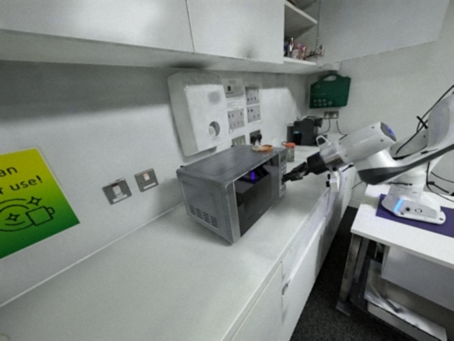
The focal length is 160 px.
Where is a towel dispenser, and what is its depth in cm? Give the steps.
Location: (200, 109)
Endpoints: (174, 115), (226, 104)
Size in the image = √((226 - 174)² + (115 - 104)²) = 53 px
Real size ≈ 26.6 cm
Distance = focal length × real size / size in the image = 160 × 26.6 / 53 = 80.3 cm
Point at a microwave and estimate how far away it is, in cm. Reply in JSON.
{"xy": [237, 189], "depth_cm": 54.0}
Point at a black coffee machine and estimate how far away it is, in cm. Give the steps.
Location: (304, 128)
Endpoints: (310, 117), (310, 146)
Size in the image = 146 - 117 = 29 px
Real size ≈ 26.6 cm
Distance = focal length × real size / size in the image = 160 × 26.6 / 29 = 146.8 cm
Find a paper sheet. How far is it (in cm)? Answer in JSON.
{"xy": [251, 99], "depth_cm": 118.6}
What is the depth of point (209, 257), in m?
0.564
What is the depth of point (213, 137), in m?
0.813
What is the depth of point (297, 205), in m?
0.768
